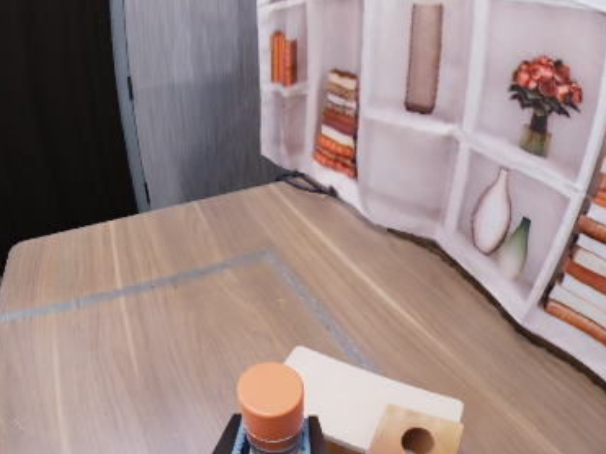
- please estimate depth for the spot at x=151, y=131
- It's roughly 177.8 cm from the lens.
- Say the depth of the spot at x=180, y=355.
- That's 41.5 cm.
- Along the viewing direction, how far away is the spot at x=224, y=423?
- About 34.5 cm.
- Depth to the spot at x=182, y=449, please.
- Roughly 31.3 cm.
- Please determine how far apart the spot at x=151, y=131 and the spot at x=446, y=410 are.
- The distance is about 189.5 cm.
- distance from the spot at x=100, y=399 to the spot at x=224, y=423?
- The distance is about 14.7 cm.
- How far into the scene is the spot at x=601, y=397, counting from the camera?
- Its depth is about 32.6 cm.
